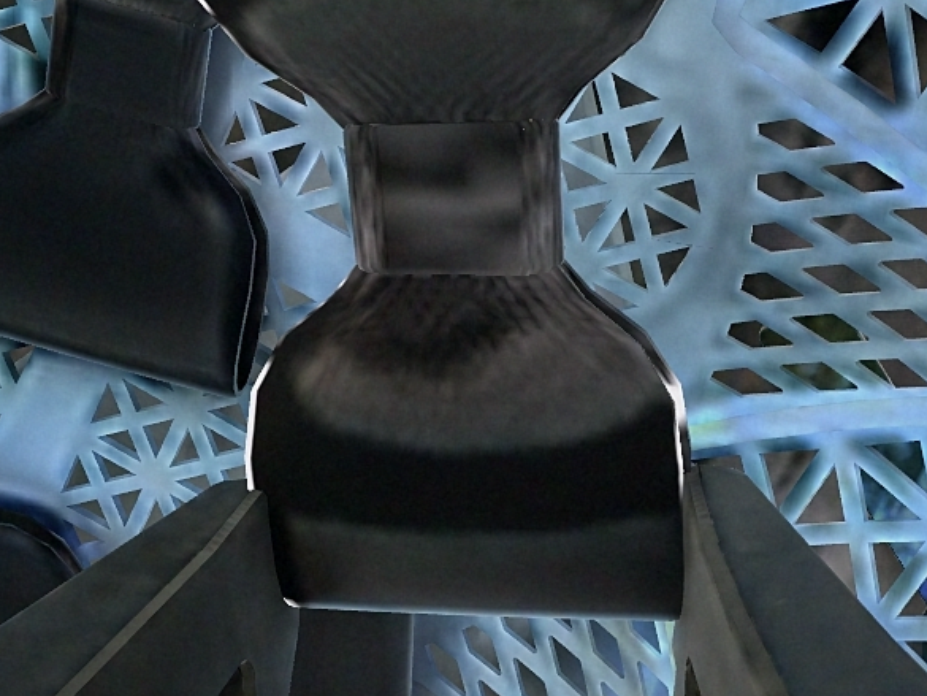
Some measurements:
Horizontally, the light blue lattice basket near (726, 86) is offset from the gripper to the right.
The fingertips would draw level with the light blue lattice basket near (726, 86) after a forward move of 4.3 cm.
In the pointing direction, the distance still to close between the jaws and the bow near (121, 159) is 4.0 cm.
The side of the gripper that the bow near (121, 159) is on is the left.
